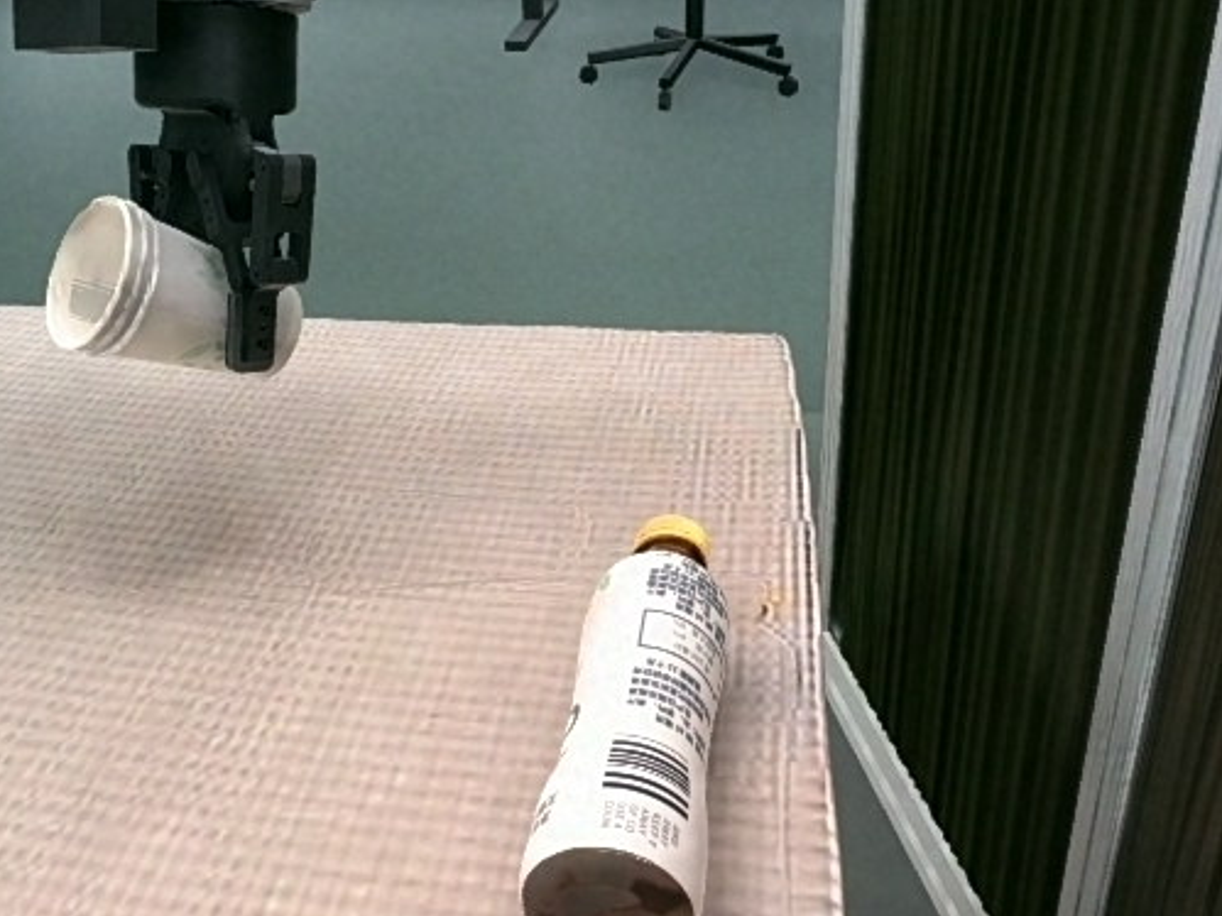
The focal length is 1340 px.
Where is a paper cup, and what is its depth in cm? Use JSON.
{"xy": [113, 231], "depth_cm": 63.6}
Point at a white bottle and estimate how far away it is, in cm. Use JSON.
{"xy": [579, 868], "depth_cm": 43.7}
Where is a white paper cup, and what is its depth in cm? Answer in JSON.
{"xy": [204, 344], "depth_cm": 62.5}
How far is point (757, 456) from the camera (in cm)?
76.5
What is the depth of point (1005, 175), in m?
1.005
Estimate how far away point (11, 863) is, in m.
0.518
